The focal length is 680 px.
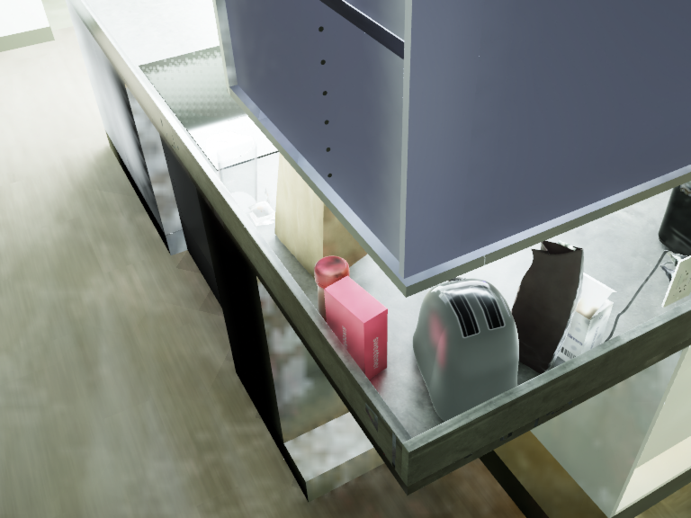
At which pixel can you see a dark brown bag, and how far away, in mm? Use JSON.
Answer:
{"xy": [551, 294], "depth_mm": 1251}

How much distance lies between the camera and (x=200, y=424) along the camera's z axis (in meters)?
2.322

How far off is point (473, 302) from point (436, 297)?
7.0 centimetres

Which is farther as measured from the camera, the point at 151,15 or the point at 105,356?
the point at 151,15

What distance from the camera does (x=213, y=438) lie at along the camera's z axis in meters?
2.277

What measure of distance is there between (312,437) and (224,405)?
40.7 cm

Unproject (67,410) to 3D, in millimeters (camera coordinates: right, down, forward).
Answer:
(-969, 529, 2383)

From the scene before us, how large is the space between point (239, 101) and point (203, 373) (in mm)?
1460

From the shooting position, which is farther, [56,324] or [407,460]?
[56,324]

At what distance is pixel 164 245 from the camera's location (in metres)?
3.049

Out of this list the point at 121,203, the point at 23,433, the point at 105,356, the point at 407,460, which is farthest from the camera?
the point at 121,203

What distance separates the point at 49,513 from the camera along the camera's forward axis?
2.094 meters

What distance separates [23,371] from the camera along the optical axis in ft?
8.273

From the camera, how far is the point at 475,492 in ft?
6.887

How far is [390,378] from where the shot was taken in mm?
1352

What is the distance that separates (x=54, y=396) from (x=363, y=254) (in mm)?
1477

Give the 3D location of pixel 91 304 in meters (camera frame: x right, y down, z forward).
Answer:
(-1.035, 0.185, 2.779)

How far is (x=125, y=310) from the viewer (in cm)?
274.5
